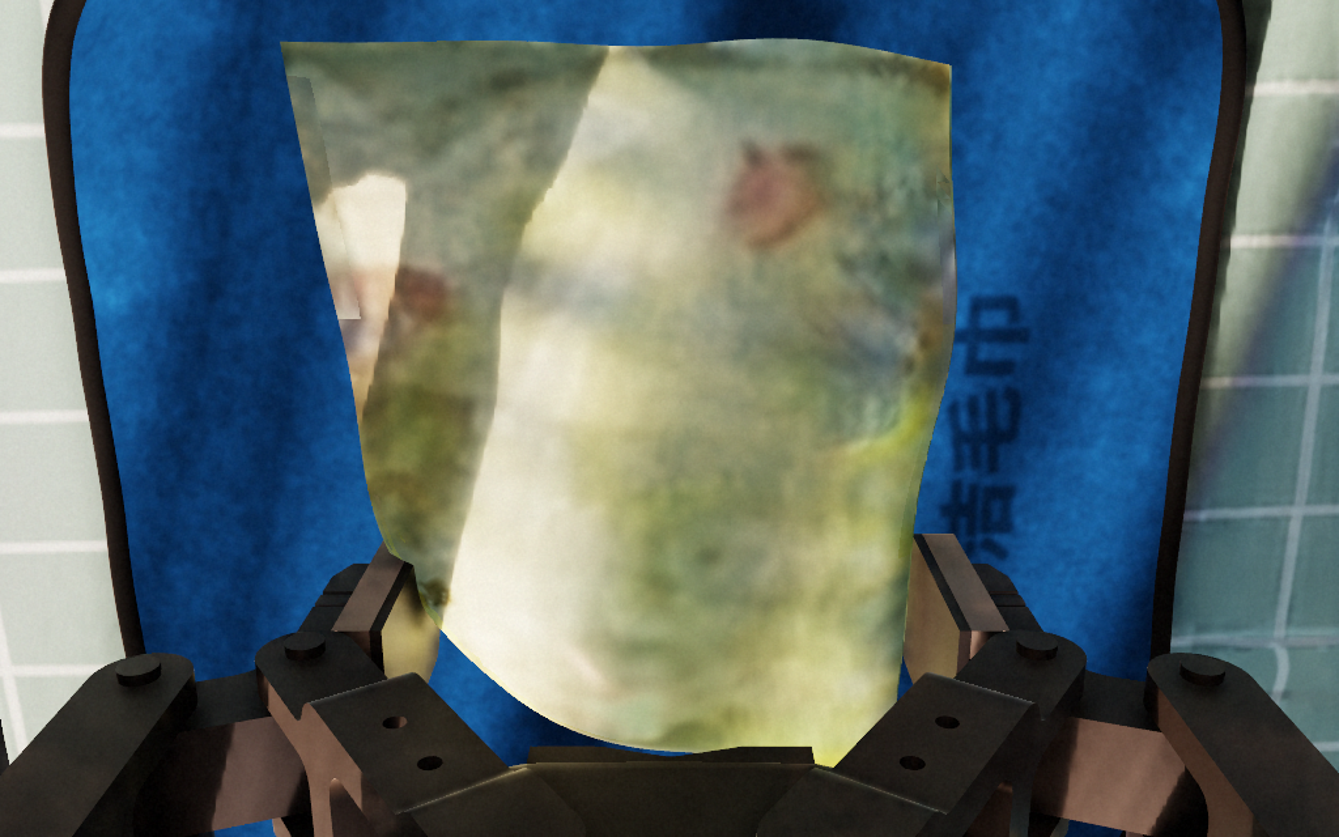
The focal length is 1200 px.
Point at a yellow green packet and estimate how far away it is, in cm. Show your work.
Pixel: (604, 399)
Opposite edges: (617, 45), (623, 745)
Size in pixels = sqrt((623 - 617)**2 + (745 - 45)**2) = 700 px
Physical size ~ 10.2 cm
Distance from the camera = focal length * physical size / size in pixels = 1200 * 10.2 / 700 = 17.5 cm
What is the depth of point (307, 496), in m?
0.330
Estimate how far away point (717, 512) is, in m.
0.164
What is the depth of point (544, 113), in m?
0.155
